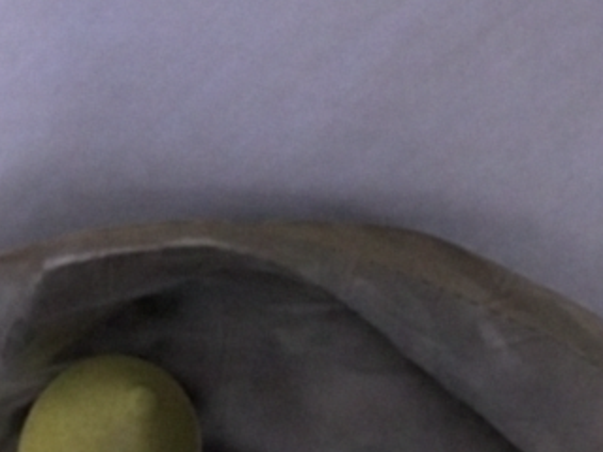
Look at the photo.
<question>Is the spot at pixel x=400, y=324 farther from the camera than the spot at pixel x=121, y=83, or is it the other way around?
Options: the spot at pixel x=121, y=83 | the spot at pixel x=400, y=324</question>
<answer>the spot at pixel x=121, y=83</answer>
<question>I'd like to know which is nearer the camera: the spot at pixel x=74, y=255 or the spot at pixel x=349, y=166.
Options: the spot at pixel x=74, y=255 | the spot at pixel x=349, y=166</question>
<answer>the spot at pixel x=74, y=255</answer>
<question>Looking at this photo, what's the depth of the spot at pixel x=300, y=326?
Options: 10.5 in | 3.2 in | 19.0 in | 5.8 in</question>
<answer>5.8 in</answer>
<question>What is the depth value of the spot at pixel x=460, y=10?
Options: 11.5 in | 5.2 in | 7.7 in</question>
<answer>5.2 in</answer>
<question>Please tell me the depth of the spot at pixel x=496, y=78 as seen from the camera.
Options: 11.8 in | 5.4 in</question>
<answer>5.4 in</answer>
